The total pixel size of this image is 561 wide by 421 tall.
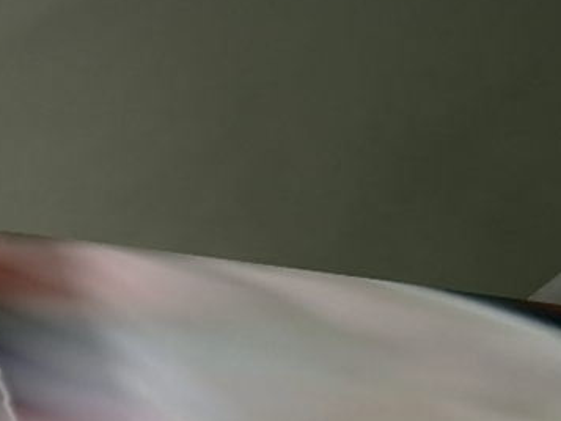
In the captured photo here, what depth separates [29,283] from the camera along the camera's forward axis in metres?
0.190

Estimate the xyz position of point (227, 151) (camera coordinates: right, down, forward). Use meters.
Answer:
(-0.130, -0.127, 1.276)

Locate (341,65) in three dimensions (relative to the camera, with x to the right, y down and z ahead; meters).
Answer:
(0.108, -0.327, 1.460)

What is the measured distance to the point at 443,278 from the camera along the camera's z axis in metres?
1.174

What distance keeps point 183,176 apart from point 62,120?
32.8 centimetres

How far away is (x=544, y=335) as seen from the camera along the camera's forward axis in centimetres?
19.6

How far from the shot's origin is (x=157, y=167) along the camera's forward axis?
1.228 metres

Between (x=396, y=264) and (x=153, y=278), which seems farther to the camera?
(x=396, y=264)

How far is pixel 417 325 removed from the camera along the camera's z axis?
0.190 m

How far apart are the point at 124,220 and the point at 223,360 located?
3.320 feet

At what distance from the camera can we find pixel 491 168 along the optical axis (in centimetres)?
133.6

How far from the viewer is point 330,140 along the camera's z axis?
4.358ft

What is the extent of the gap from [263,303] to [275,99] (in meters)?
1.223

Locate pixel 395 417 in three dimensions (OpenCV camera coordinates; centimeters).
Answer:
(2.9, 5.8, 17.1)

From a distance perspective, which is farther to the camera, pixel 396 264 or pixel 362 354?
pixel 396 264

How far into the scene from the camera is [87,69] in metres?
1.364

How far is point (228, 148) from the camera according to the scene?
128.2cm

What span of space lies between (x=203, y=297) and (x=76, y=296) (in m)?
0.045

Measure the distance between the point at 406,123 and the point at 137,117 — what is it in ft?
1.887

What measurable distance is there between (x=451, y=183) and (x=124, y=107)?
2.303 feet
